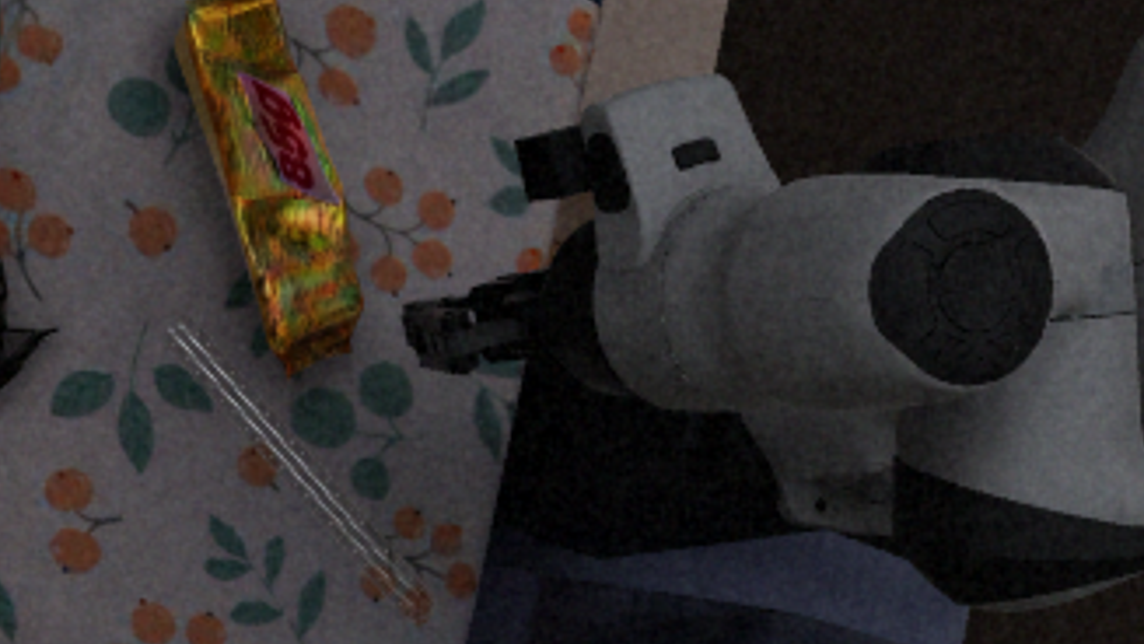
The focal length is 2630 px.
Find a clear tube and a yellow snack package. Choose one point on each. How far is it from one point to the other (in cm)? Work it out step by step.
Clear tube: at (260, 414), depth ≈ 131.6 cm
Yellow snack package: at (278, 239), depth ≈ 130.3 cm
Offset across the image ≈ 8.7 cm
Depth offset = 131.6 − 130.3 = 1.3 cm
Straight-line distance = √(offset across the image² + depth offset²) = √(8.7² + 1.3²) = 8.8 cm
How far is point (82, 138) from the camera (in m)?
1.303
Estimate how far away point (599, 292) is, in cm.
103.2
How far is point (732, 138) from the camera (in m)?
1.038
